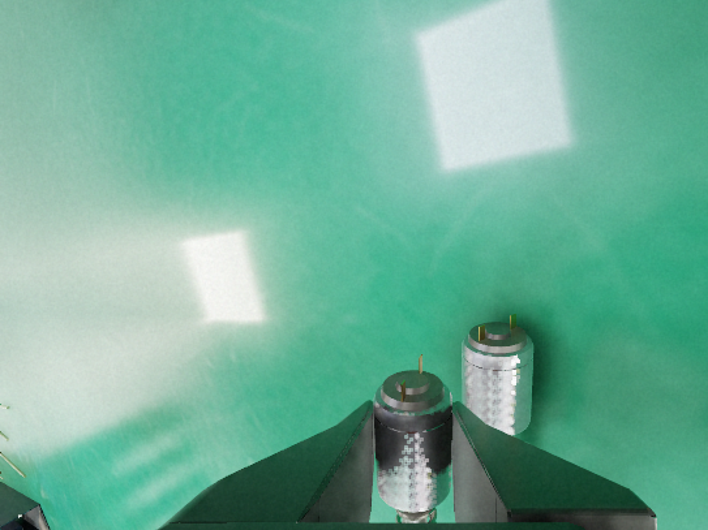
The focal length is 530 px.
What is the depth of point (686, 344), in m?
0.152
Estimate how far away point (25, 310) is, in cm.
58.5
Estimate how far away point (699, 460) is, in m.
0.159
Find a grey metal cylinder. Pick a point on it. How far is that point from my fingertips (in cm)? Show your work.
Where the fingertips would meet: at (414, 450), depth ≈ 15.0 cm
Grey metal cylinder: at (415, 478), depth ≈ 13.7 cm
Ahead = object depth − fingertip depth = 13.7 − 15.0 = -1.3 cm
Right of the fingertips ≈ 0.0 cm
Down from the fingertips ≈ 0.3 cm
Straight-line distance = √(ahead² + right² + down²) = √((-1.3)² + 0.0² + 0.3²) = 1.3 cm
